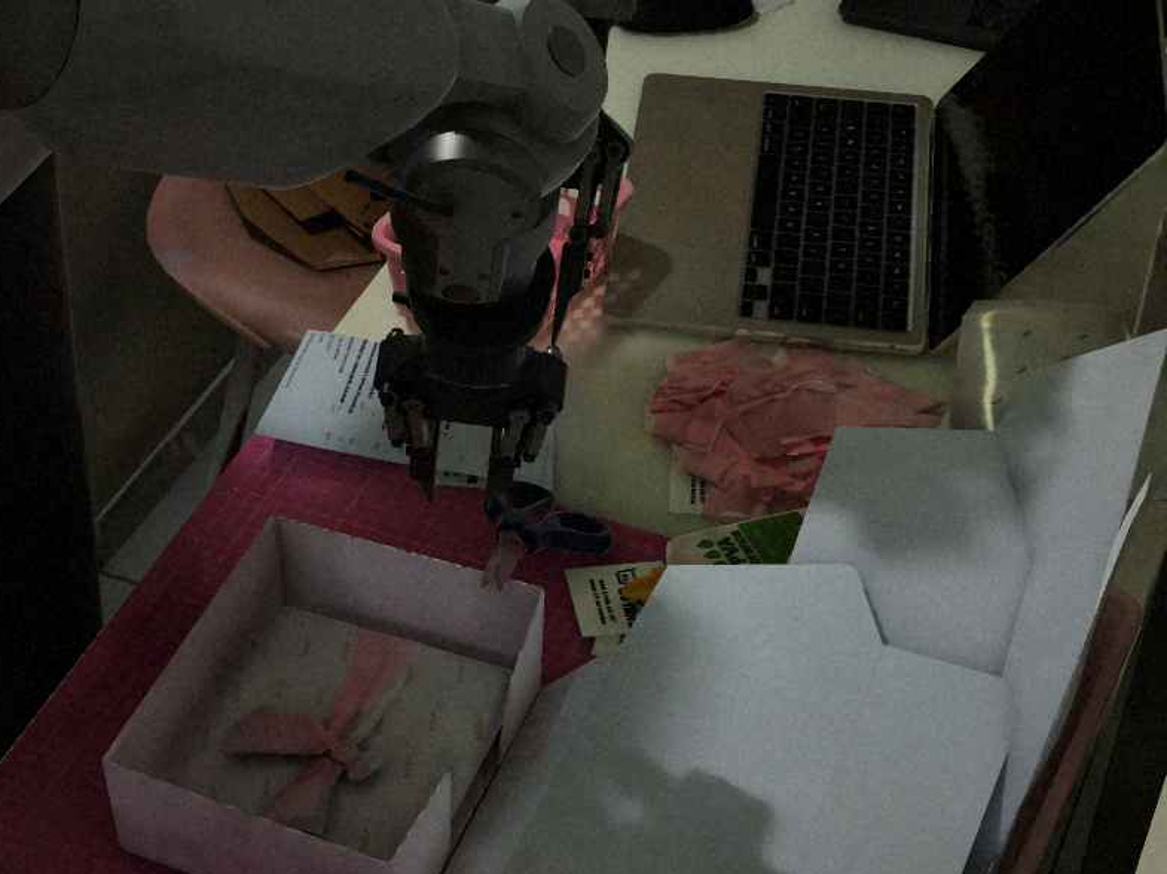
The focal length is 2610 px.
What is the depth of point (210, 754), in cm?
142.5
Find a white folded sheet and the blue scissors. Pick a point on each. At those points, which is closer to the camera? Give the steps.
White folded sheet: at (711, 754), depth ≈ 134.7 cm
Blue scissors: at (593, 532), depth ≈ 158.6 cm
Depths: 134.7 < 158.6
Closer: white folded sheet
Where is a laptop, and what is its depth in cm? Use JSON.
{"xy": [840, 256], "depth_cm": 180.0}
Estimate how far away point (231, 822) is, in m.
1.343
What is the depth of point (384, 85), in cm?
98.4
